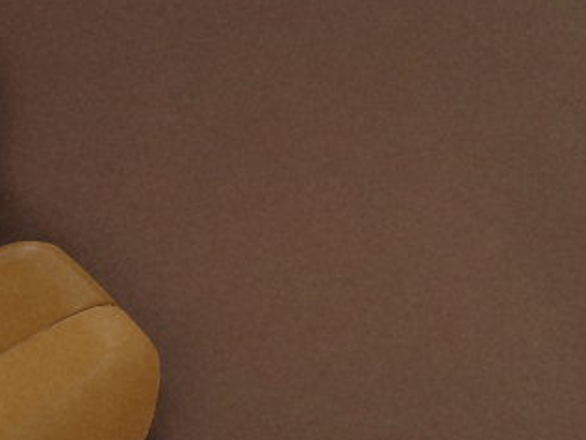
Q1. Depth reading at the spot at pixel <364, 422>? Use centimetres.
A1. 21.7 centimetres

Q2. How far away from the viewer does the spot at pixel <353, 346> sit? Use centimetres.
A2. 22.6 centimetres

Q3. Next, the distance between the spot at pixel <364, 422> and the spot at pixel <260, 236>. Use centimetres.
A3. 3.9 centimetres

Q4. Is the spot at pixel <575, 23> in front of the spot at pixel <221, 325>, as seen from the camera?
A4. no

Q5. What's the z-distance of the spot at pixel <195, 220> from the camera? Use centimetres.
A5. 23.4 centimetres

